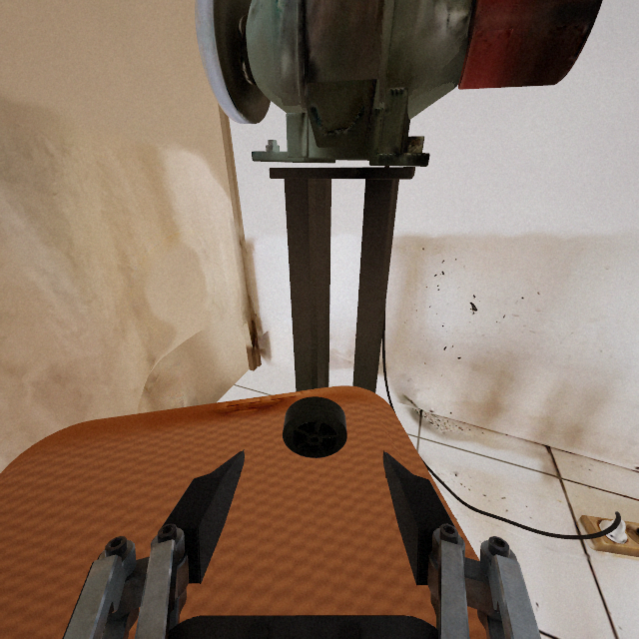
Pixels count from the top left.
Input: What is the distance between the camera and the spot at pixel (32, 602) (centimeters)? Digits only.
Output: 12.9
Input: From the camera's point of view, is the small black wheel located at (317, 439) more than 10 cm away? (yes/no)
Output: Yes.
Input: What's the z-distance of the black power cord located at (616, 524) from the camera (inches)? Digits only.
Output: 19.8
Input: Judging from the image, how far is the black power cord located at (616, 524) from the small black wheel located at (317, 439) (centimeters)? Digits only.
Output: 67.0
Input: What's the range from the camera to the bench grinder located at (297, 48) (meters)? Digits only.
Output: 0.271
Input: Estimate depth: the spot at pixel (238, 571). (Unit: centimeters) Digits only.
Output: 13.9
